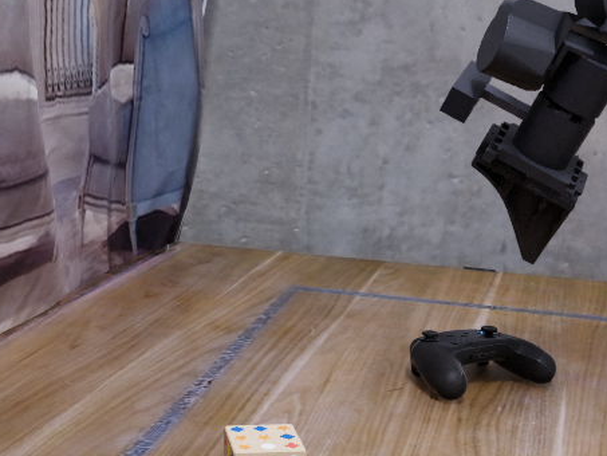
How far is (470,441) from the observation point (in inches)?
41.36

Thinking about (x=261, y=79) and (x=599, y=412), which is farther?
(x=261, y=79)

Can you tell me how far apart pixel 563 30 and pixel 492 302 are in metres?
0.637

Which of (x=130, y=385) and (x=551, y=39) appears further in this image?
(x=130, y=385)

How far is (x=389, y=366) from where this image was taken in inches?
49.64

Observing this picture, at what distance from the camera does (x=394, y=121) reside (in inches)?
69.51

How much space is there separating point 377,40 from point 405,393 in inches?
28.95

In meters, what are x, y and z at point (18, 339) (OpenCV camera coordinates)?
(-0.329, 0.129, 1.296)

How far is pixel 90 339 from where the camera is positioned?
1.308 meters

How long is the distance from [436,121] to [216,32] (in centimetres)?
37.7

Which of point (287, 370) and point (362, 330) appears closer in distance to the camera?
point (287, 370)

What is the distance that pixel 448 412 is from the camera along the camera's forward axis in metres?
1.126

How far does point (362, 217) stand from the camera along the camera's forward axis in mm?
1804

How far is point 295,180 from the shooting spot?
1823 mm

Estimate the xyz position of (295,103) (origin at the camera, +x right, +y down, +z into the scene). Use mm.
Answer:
(-13, -195, 1802)

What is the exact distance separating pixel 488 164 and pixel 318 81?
0.764m

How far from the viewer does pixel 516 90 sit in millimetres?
1711
